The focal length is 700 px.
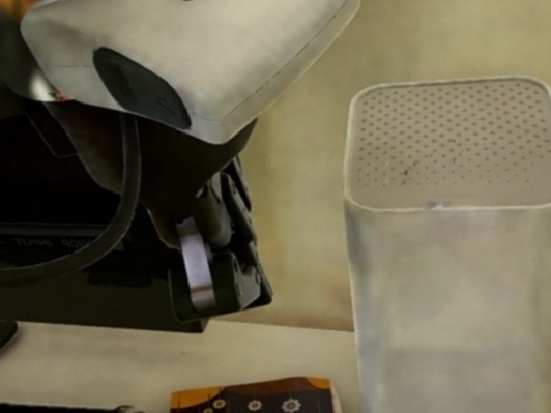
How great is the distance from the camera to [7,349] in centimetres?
56.6

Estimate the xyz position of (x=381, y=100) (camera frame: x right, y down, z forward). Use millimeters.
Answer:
(58, -58, 383)

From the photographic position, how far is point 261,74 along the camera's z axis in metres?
0.175

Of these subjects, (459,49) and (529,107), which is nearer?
(529,107)

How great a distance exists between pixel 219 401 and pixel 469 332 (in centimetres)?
18.0

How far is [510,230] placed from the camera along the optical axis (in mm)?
309

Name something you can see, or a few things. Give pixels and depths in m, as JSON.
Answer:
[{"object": "white router box", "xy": [456, 232], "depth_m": 0.314}]

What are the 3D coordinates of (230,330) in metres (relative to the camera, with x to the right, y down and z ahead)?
(-0.036, 0.100, 0.556)

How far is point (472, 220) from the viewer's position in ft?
1.016

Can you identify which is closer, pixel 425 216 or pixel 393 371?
pixel 425 216

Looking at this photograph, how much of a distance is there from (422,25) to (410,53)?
0.020 meters

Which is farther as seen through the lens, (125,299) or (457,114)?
(125,299)

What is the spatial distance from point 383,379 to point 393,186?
0.103m

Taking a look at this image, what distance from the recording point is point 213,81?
0.169 metres

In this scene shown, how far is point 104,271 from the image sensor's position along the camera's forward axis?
1.570 feet

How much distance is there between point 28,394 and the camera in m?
0.513

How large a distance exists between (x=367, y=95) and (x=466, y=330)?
5.42 inches

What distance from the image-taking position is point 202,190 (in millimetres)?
264
